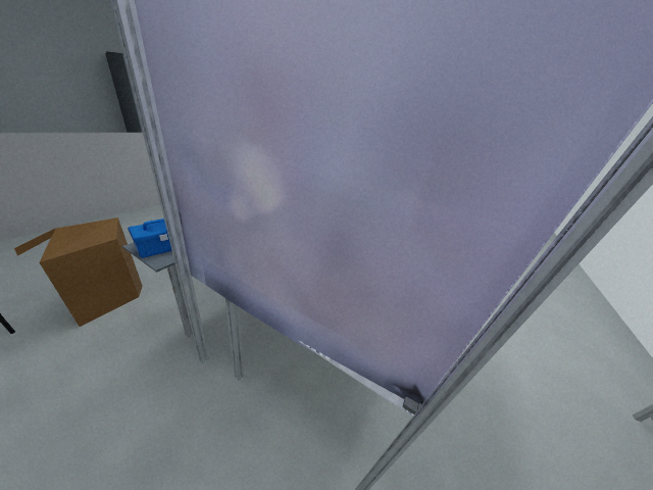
Checking the point at <374, 161> against the point at <375, 287>, the farther from the camera turns out to be the point at <375, 287>.
The camera is separated from the point at <301, 4> by 41.8 centimeters.
Measured in 3D, the distance from the point at <393, 17> to the point at <301, 4> is 17.9 centimeters.
Taking depth into account, the point at <355, 11> and the point at <459, 275> are 52.4 centimeters apart.
The distance between the lens and the point at <393, 17> is 36.6 centimeters.
From the viewpoint of this photo, the point at <459, 275> is 48.1 centimeters away.
The segment joining the point at <374, 161> and the point at <202, 270> has a length of 86.1 centimeters.
The distance between the lens and the point at <202, 270> is 97.9 centimeters.
